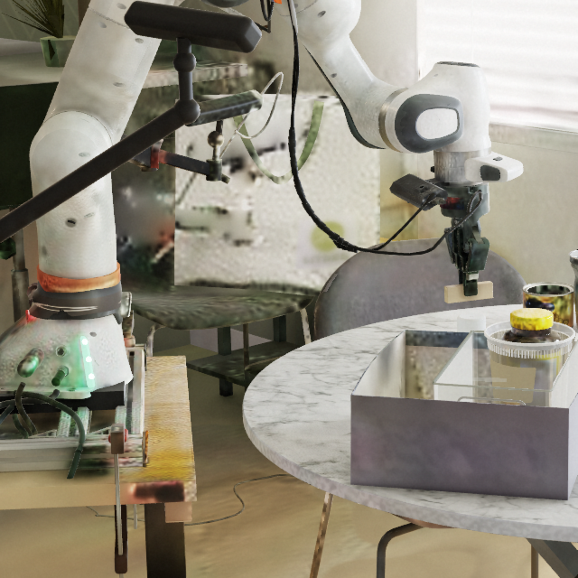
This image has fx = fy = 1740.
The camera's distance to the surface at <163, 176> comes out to 454 cm.
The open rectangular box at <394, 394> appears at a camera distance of 237 cm.
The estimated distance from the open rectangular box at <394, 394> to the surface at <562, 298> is 54 cm.
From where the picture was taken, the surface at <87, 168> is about 181 cm away.
